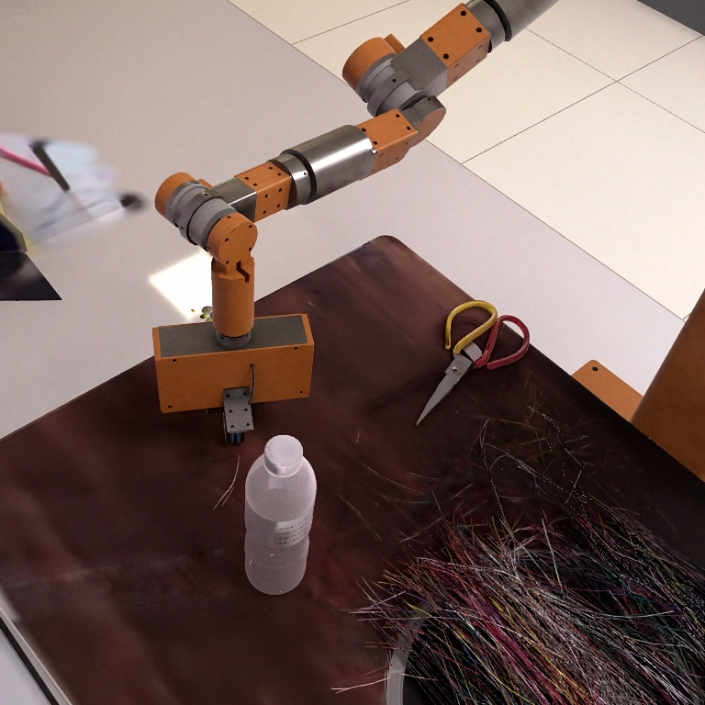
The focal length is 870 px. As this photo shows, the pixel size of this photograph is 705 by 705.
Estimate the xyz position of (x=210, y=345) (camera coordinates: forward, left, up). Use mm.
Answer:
(862, 140, 7)

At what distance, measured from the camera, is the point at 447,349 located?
1131 mm

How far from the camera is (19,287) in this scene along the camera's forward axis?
2.119 meters

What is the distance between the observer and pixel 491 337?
1.140 meters

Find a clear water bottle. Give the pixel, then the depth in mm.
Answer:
(280,561), 831 mm

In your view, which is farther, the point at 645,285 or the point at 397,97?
the point at 645,285

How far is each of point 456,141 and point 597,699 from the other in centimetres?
211.6

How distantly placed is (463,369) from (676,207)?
1754 millimetres

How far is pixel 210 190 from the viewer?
78.2cm

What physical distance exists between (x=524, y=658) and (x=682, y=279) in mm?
1781

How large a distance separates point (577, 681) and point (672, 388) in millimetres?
510

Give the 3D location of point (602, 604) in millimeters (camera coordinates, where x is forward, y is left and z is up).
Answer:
(909, -261, -263)

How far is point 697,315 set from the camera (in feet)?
3.663

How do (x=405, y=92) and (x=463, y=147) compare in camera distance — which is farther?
(x=463, y=147)

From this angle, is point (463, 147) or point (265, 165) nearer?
point (265, 165)

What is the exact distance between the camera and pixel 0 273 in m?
2.145

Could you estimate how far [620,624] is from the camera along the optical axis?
885 millimetres

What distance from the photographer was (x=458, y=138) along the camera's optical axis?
270.7cm
